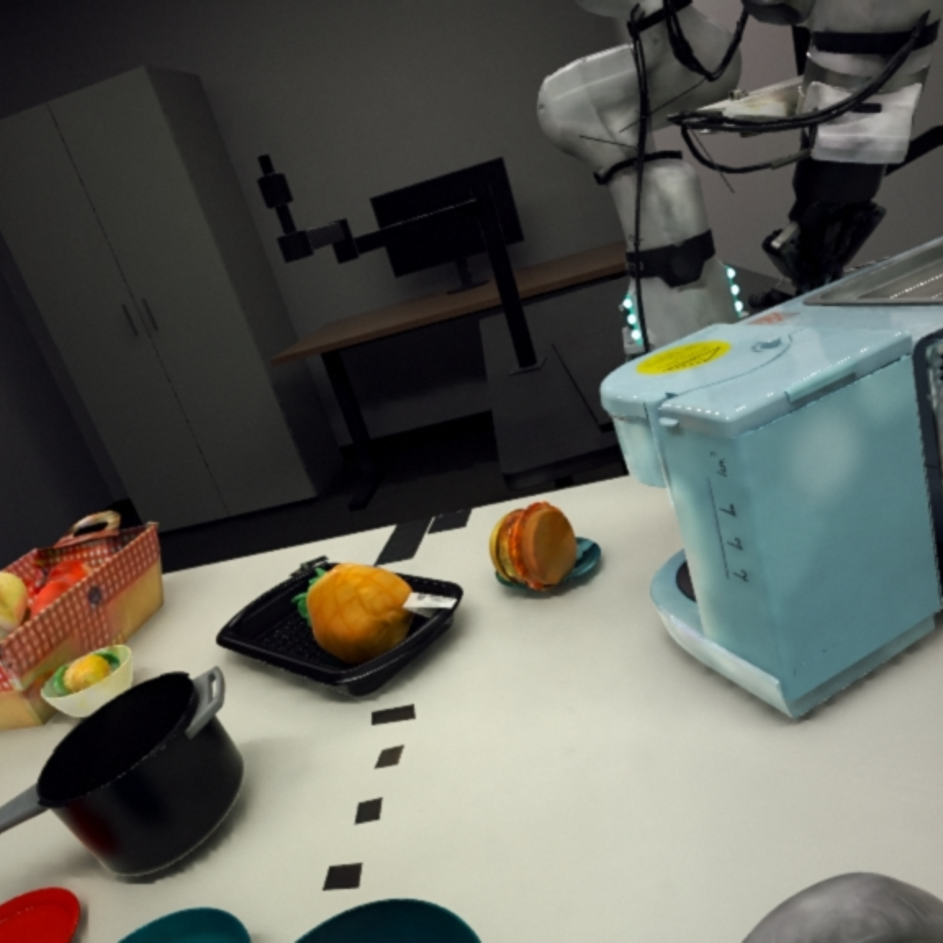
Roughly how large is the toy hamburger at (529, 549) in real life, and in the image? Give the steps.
True span ~ 8.0 cm
Edges: (494, 567), (572, 528)
Apparent span = sqrt((572 - 494)**2 + (567 - 528)**2) = 87 px
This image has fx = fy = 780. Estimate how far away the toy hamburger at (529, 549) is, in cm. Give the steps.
Depth = focal length * true span / apparent span = 780 * 8.0 / 87 = 71.7 cm
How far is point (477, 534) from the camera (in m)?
0.881
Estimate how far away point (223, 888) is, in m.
0.490
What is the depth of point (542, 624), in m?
0.668
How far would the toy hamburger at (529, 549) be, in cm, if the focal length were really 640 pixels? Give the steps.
Depth = focal length * true span / apparent span = 640 * 8.0 / 87 = 58.9 cm
